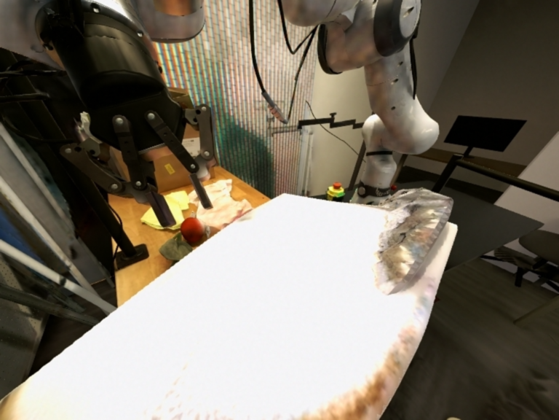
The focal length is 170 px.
The round red toy seen at [191, 231] is at a depth of 524 millimeters.
Looking through the camera, the surface at [92, 49] is about 135 millimeters away.
The surface at [355, 308] lies at roughly 110 millimeters from the camera.
From where the picture was taken, the surface at [252, 286] is about 131 millimeters away.
